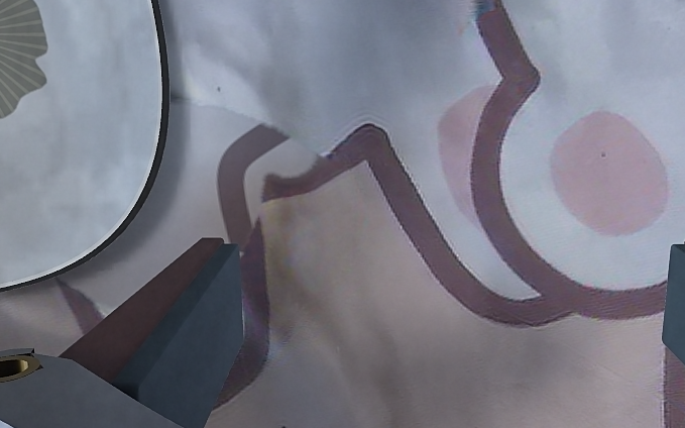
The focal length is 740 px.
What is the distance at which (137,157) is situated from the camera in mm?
247

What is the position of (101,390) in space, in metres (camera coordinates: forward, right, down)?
(0.065, -0.021, 0.015)

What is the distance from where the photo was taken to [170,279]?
0.112 m

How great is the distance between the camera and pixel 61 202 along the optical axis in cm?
26.4

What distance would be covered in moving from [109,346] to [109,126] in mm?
184

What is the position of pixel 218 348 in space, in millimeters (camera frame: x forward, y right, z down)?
(118, -20, 22)

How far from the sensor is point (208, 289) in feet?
0.365

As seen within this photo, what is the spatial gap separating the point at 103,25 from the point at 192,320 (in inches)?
7.11

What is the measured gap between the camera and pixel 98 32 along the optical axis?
0.836 ft

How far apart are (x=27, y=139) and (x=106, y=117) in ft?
0.112

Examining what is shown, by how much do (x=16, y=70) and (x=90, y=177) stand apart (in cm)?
4.8

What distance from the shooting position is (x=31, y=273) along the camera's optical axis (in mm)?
256

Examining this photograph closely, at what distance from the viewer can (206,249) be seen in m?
0.128

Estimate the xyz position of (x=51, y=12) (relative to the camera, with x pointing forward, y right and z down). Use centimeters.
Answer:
(26.0, -10.0, -6.9)

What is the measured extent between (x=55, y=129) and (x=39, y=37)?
3.2cm

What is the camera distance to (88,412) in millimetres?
61

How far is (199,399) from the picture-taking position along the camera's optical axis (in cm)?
10.5
